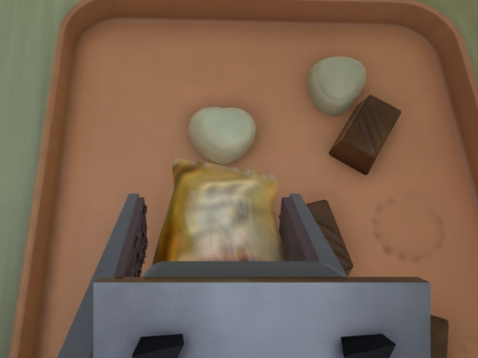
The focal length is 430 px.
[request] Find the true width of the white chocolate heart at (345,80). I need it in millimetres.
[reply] roughly 28 millimetres
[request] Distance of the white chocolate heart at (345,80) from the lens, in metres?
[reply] It's 0.23 metres away.
